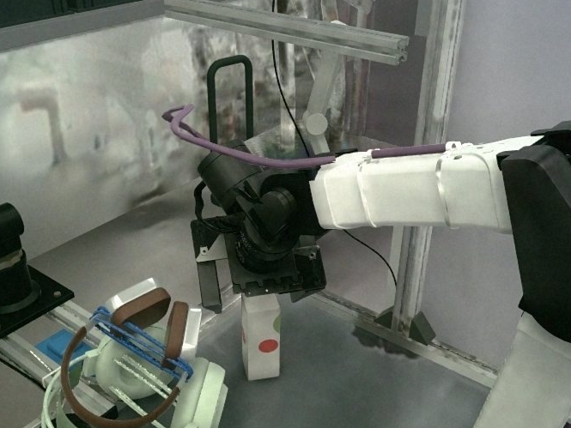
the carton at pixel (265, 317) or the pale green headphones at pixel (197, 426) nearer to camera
pale green headphones
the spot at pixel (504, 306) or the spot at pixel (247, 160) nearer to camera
spot at pixel (247, 160)
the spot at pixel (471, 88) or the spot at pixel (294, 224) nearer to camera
spot at pixel (294, 224)
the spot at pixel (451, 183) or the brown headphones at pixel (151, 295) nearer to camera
spot at pixel (451, 183)
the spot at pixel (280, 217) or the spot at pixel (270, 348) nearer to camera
spot at pixel (280, 217)
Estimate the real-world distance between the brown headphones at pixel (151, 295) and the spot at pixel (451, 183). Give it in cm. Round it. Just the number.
38
